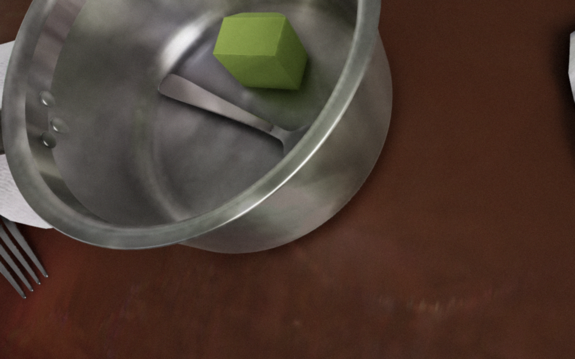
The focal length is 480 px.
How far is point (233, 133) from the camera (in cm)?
24.0
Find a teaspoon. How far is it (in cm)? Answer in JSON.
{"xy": [210, 102], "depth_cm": 24.2}
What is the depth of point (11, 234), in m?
0.28
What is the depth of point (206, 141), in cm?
24.5
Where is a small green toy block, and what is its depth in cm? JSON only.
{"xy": [254, 41], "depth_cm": 21.1}
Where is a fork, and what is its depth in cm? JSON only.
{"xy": [18, 235], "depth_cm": 26.6}
